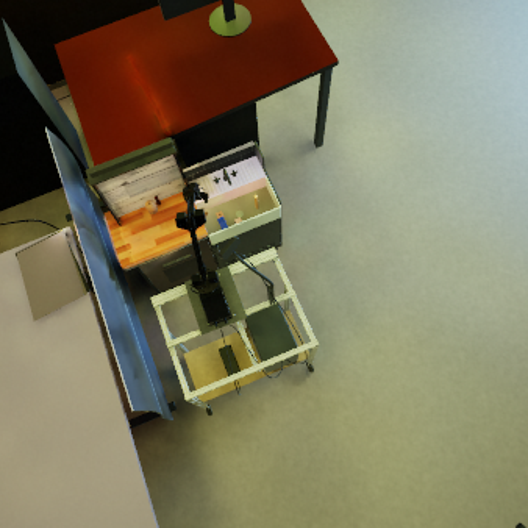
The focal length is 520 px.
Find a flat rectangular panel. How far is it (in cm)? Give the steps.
Position in the image: (42, 263)
Edge pixels: (25, 285), (77, 261)
Size in pixels = sqrt((77 - 25)^2 + (285 - 261)^2) = 57 px
Actual size ≈ 22.2 cm
Distance = focal length * actual size / size in pixels = 520 * 22.2 / 57 = 202.5 cm
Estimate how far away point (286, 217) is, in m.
2.82
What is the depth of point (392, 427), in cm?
237.3
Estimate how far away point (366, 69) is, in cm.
314.8
